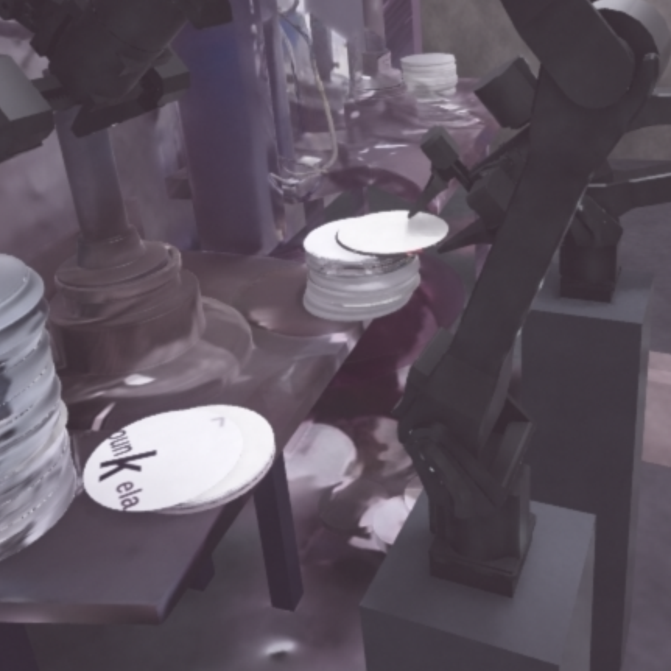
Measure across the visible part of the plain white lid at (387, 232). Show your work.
Actual size ≈ 13.5 cm
Endpoints: (338, 232), (446, 232)
Apparent size = 446 − 338 = 108 px
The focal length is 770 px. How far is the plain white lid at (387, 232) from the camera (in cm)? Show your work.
Distance = focal length × actual size ÷ apparent size = 770 × 13.5 ÷ 108 = 96.2 cm
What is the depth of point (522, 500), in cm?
52.8
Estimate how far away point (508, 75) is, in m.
0.847
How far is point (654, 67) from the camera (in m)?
0.365
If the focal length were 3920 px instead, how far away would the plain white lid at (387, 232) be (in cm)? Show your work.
Distance = focal length × actual size ÷ apparent size = 3920 × 13.5 ÷ 108 = 490.0 cm
